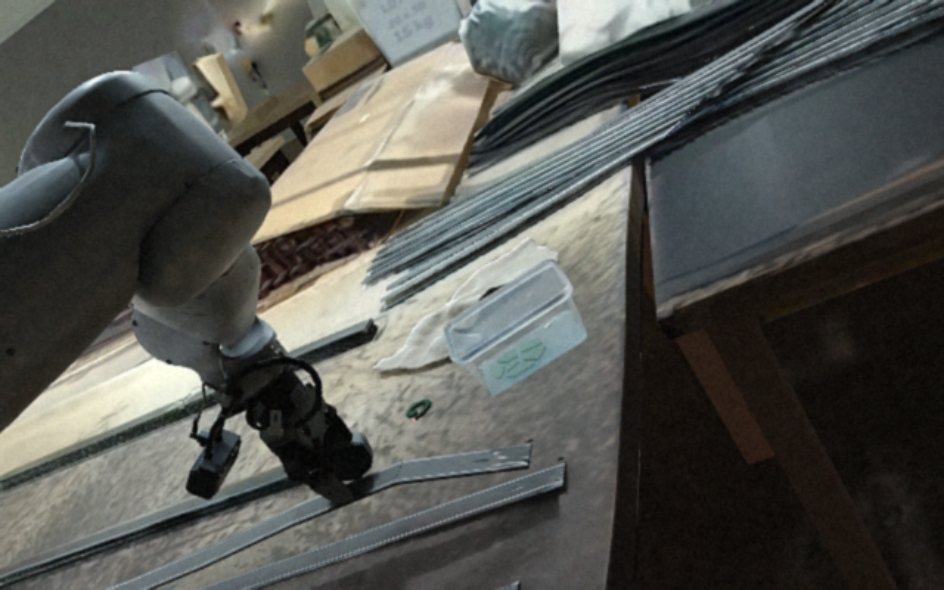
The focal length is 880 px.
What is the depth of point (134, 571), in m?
1.236
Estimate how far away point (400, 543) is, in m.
0.934
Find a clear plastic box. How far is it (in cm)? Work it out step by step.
Location: (546, 334)
Edges: (478, 381), (581, 316)
Span in pixels = √((581 - 478)² + (381 - 316)²) = 122 px
Physical span ≈ 14.7 cm
Distance from the camera = focal length · physical span / span in pixels = 880 · 14.7 / 122 = 106.0 cm
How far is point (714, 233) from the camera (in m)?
1.156
